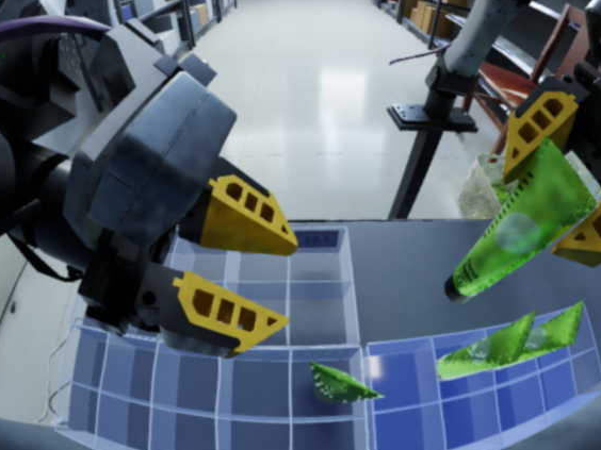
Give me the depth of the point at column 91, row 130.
141.1 cm
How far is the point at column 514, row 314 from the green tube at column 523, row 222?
26.3 cm
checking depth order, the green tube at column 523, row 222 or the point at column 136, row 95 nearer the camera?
the point at column 136, row 95
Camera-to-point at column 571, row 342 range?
12.7 cm
